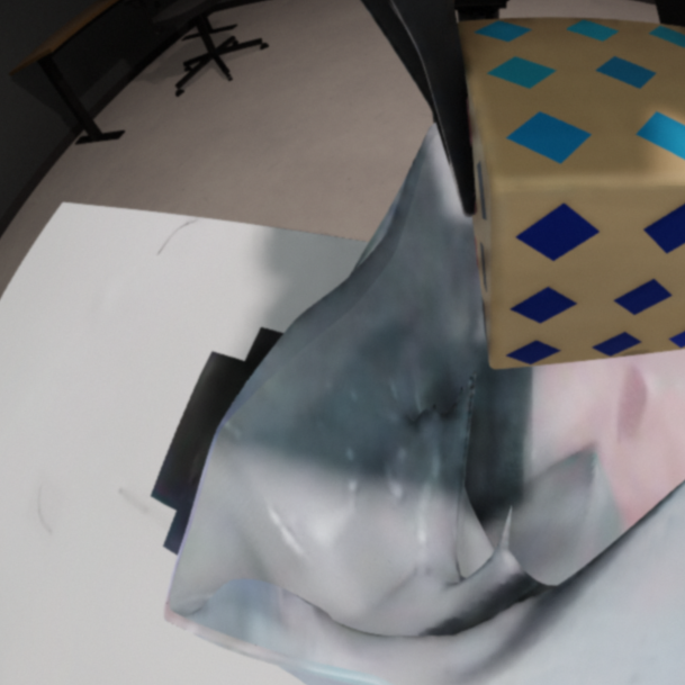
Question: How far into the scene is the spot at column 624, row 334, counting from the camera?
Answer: approximately 0.076m

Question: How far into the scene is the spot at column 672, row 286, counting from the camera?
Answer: approximately 0.060m

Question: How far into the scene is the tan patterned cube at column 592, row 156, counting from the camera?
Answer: approximately 0.045m

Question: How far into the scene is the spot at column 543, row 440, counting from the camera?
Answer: approximately 0.184m

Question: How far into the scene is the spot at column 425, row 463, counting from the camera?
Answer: approximately 0.141m

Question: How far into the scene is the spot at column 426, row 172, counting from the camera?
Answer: approximately 0.174m

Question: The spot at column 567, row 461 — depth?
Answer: approximately 0.172m

